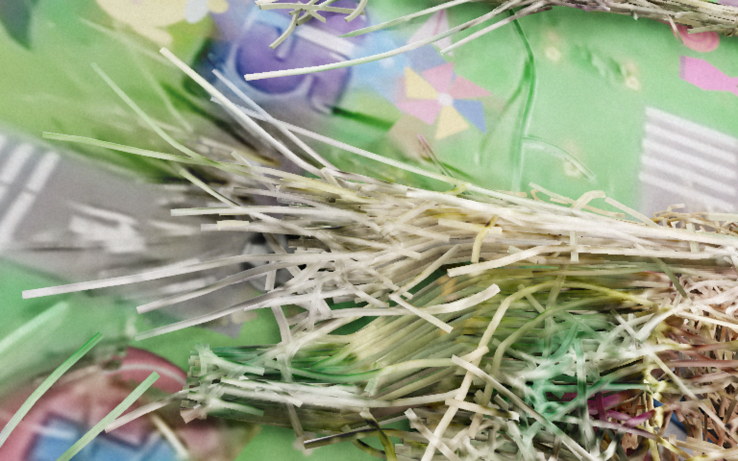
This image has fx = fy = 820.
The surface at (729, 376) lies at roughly 37.2 cm from the camera.
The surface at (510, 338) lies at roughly 37.2 cm from the camera.
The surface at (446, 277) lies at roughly 40.5 cm from the camera.
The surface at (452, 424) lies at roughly 36.1 cm from the camera.
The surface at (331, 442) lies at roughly 32.8 cm from the camera.
